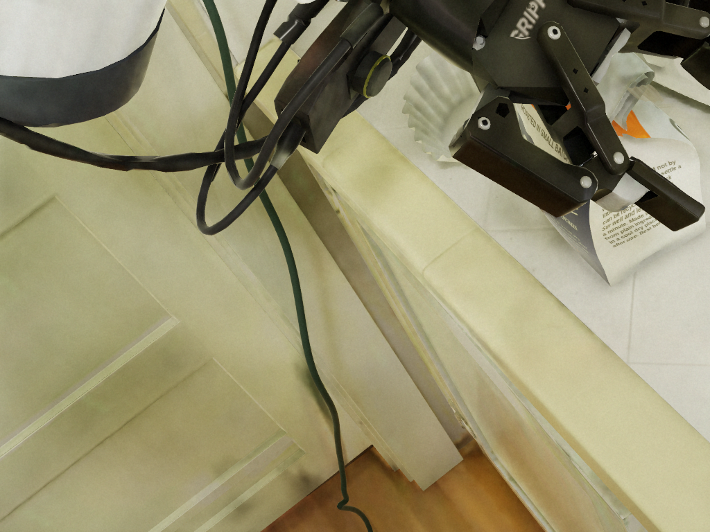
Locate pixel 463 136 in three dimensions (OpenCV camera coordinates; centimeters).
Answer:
(4.4, -5.2, 37.6)

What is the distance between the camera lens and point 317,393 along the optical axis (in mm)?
1500

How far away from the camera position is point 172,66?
2.852 feet

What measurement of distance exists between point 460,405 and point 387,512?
39.1 centimetres

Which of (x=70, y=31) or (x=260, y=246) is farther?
(x=260, y=246)

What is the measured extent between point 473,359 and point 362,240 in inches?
8.31

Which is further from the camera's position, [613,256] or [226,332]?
[226,332]

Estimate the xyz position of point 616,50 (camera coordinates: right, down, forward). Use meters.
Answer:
(0.110, -0.091, 0.394)

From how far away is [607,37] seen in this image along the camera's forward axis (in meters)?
0.394

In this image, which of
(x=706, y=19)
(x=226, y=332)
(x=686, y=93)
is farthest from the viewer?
(x=226, y=332)

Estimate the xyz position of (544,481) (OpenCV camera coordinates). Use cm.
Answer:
(20.4, 23.2, 100.6)

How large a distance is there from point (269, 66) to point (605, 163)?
177 millimetres

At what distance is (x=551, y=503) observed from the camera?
109.4 cm

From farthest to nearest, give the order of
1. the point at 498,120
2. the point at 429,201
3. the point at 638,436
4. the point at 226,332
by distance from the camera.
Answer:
the point at 226,332
the point at 429,201
the point at 638,436
the point at 498,120

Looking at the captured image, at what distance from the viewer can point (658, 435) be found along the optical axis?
545 millimetres

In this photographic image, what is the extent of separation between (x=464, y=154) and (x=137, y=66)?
13.9 centimetres

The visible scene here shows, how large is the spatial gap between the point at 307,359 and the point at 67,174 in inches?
13.26

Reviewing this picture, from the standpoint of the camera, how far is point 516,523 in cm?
149.5

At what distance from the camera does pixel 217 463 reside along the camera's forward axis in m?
1.490

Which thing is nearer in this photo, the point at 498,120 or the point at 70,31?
the point at 70,31

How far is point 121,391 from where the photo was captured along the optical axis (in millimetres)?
1270

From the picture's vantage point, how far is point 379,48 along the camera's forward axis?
467 mm

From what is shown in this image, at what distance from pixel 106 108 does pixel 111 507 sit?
1.156 meters
